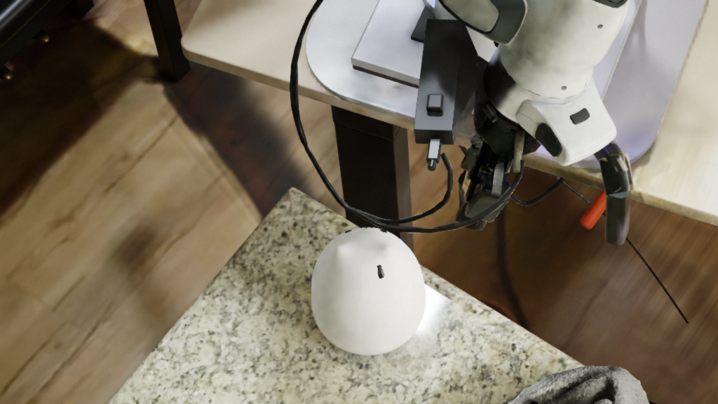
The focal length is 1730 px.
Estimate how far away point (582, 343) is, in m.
2.766
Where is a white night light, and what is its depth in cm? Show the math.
Position in the image: (339, 274)
Edge pixels: (311, 291), (425, 291)
Apparent span = 425 - 311 = 114 px
Physical span: about 11.9 cm
Depth = focal length * physical span / apparent span = 1730 * 11.9 / 114 = 180.6 cm
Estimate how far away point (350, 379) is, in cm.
182.6
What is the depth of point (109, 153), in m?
2.990
